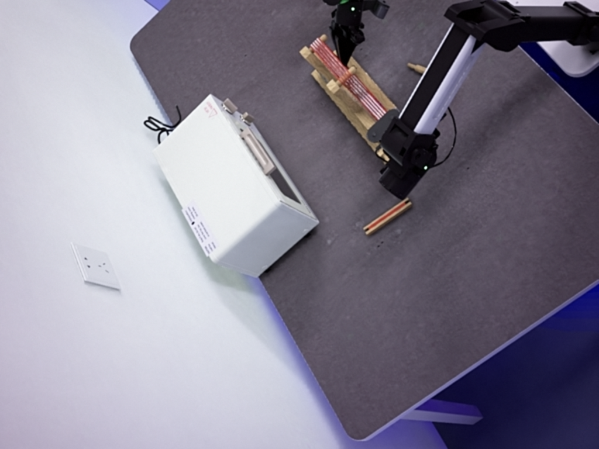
The shuttle near x=382, y=223 and the white toaster oven near x=236, y=222 are 0.3 meters apart.
Of the warp near x=326, y=53 and the point at x=252, y=73, the lower depth value goes to the warp near x=326, y=53.
The photo places the white toaster oven near x=236, y=222 at a depth of 1.6 meters.
Of the point at x=264, y=51 and the shuttle near x=382, y=223, the one farther from the camera is the point at x=264, y=51.
The point at x=431, y=52 appears at a camera distance of 1.7 meters.
